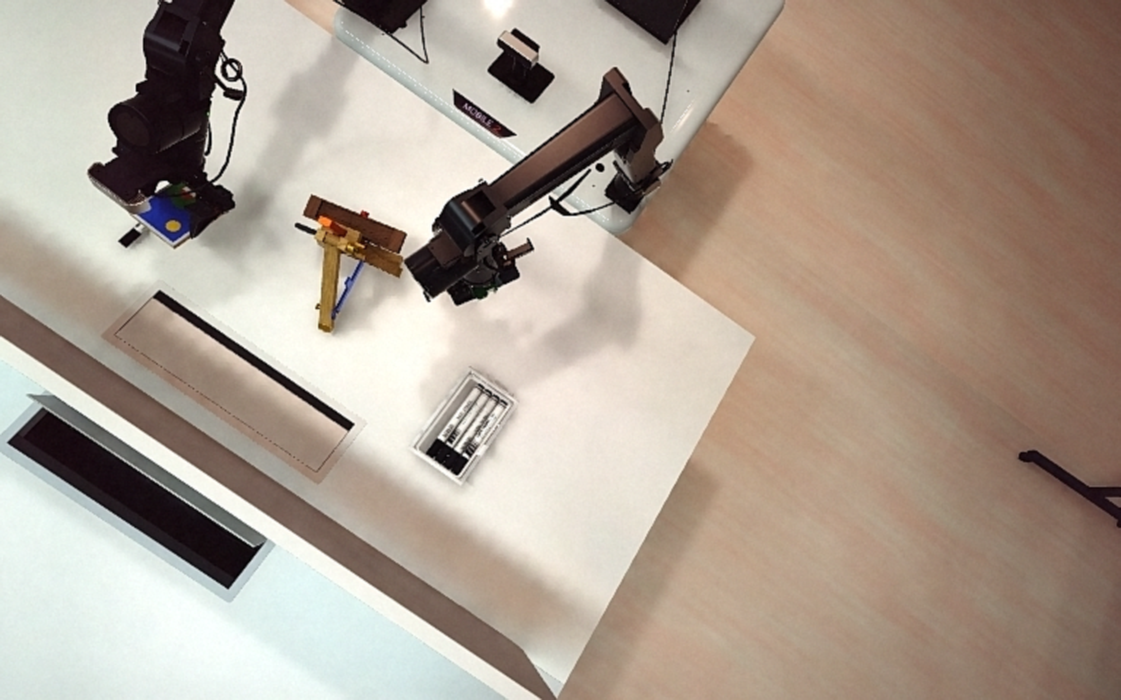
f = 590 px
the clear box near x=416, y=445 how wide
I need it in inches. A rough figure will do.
Approx. 4 inches.
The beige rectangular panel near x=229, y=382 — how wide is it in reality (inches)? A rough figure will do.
Approx. 3 inches.
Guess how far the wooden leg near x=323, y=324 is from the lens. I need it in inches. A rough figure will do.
Approx. 37 inches.
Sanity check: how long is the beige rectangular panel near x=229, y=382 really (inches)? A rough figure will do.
Approx. 14 inches.
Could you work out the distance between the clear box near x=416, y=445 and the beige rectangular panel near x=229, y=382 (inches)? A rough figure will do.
Approx. 12 inches.
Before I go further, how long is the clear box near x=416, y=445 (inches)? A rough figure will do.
Approx. 6 inches.
